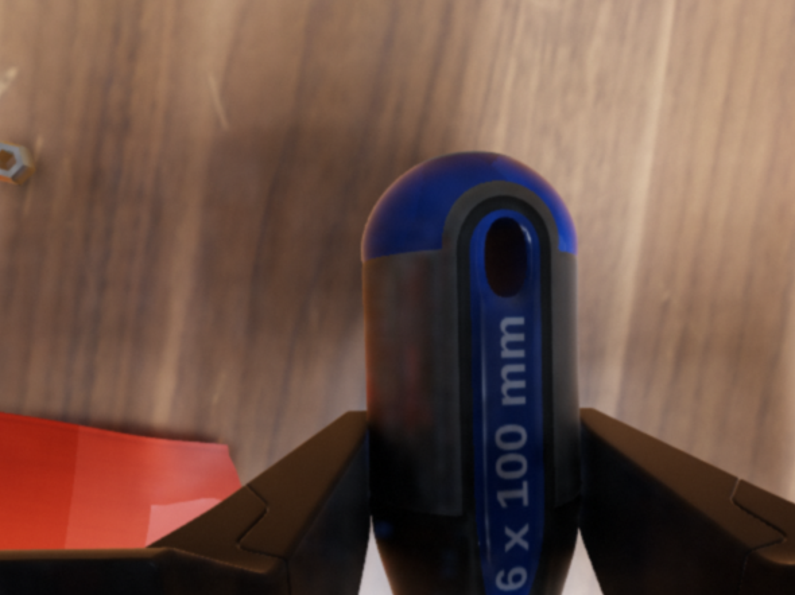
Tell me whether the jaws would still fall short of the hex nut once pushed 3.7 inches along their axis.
Nope.
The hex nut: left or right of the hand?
Left.
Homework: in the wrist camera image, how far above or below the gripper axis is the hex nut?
Up by 1.5 inches.
